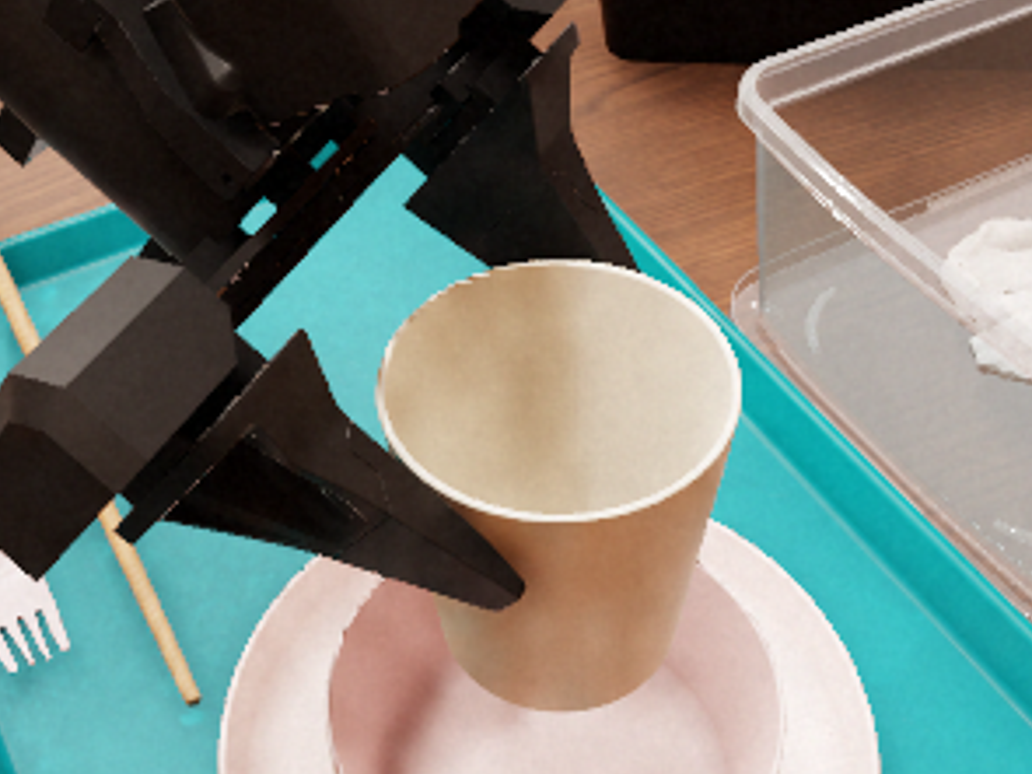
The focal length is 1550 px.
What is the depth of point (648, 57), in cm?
71.5
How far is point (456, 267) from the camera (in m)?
0.615
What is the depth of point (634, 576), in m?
0.319
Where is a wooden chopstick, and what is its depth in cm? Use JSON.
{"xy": [124, 548], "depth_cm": 50.6}
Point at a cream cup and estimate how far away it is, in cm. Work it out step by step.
Location: (624, 397)
Endpoints: (476, 682), (596, 262)
Apparent size = sqrt((596 - 476)^2 + (682 - 262)^2) = 437 px
Real size: about 10.0 cm
Depth = focal length * real size / apparent size = 1550 * 10.0 / 437 = 35.5 cm
